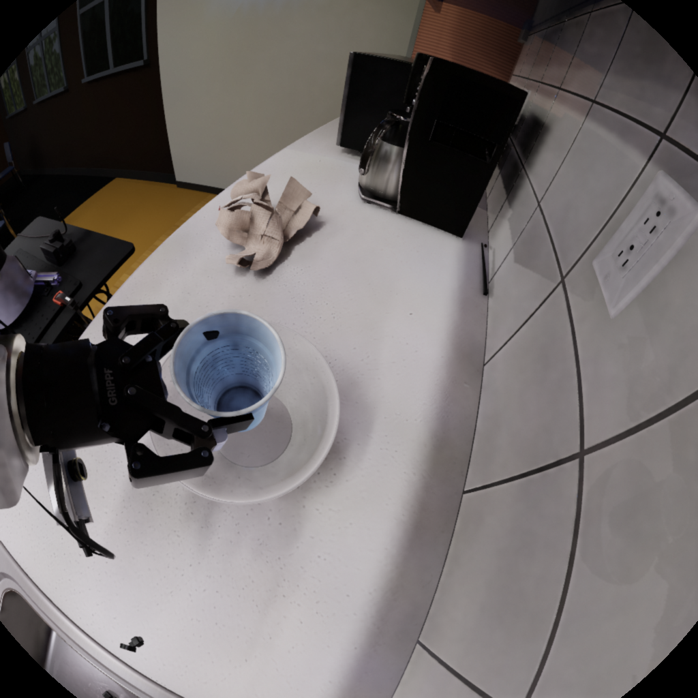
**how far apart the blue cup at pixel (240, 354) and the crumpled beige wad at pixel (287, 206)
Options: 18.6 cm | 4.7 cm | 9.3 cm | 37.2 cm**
37.2 cm

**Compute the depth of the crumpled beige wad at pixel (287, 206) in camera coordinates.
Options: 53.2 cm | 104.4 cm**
53.2 cm

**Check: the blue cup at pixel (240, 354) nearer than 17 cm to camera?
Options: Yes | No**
No

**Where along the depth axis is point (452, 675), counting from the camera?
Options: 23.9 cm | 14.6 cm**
14.6 cm

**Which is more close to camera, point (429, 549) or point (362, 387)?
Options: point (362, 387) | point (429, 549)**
point (429, 549)

